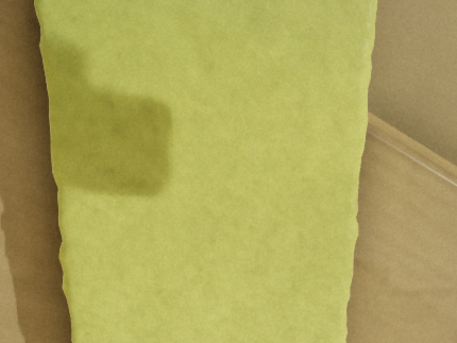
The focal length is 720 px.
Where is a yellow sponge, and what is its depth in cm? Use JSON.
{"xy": [147, 106], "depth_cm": 15.4}
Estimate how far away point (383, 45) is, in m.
0.206
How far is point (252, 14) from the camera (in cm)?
14.6
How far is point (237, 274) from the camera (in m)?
0.171
